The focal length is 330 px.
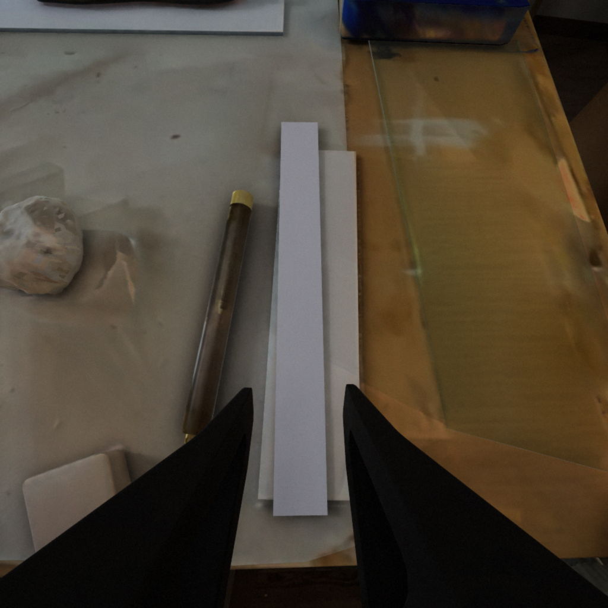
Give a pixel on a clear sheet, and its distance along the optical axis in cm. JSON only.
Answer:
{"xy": [486, 217], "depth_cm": 19.4}

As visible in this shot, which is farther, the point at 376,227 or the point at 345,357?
the point at 376,227

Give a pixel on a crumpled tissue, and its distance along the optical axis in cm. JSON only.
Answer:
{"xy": [25, 231], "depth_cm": 15.1}

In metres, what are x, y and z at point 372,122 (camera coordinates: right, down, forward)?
(0.046, -0.122, 0.219)

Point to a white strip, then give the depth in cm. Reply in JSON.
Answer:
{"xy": [297, 262], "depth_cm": 18.0}

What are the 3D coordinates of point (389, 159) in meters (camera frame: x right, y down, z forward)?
(0.055, -0.093, 0.210)

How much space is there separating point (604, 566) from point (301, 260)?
0.211 meters

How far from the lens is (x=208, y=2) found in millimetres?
244

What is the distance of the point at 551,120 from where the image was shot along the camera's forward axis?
8.77 inches

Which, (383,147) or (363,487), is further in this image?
(383,147)

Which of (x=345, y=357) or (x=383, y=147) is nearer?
(x=345, y=357)

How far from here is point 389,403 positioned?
0.162 metres

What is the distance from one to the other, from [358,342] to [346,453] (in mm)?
75

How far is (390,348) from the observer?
17.0 centimetres

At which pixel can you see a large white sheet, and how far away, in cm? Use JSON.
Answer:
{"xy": [231, 24], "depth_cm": 24.2}

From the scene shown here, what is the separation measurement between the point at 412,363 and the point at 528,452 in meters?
0.066

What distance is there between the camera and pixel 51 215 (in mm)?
160

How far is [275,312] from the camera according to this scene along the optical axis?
0.173m

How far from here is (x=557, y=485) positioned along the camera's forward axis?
15.2 centimetres

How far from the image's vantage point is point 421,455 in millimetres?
66

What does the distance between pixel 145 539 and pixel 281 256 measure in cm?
14.7
